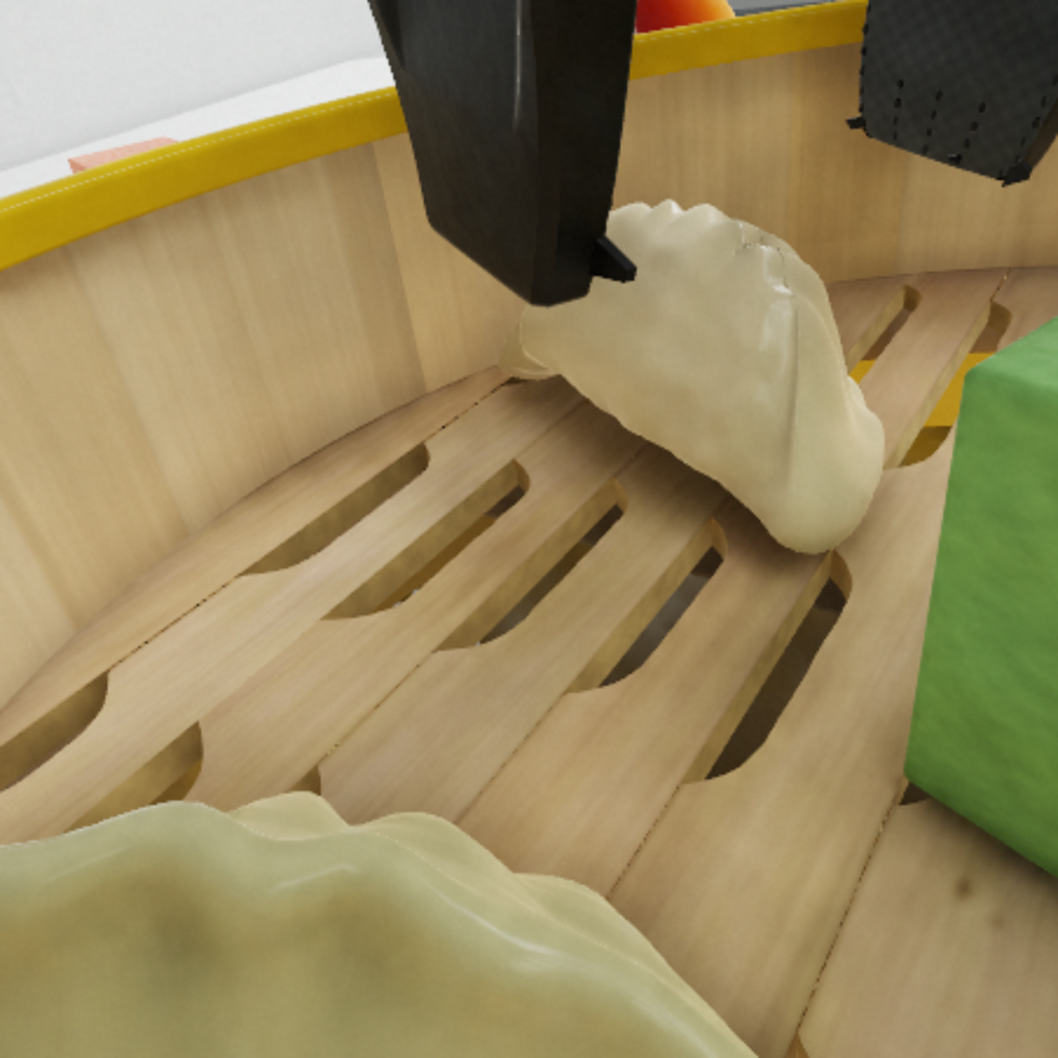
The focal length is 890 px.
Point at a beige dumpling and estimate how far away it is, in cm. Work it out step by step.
Pixel: (782, 441)
Edges: (669, 451), (794, 250)
Size in pixels = sqrt((794 - 669)^2 + (451 - 250)^2) = 237 px
True size ≈ 2.4 cm
Distance = focal length * true size / size in pixels = 890 * 2.4 / 237 = 9.0 cm
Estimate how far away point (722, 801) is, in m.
0.066
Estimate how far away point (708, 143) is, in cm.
13.3
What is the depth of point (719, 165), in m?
0.135
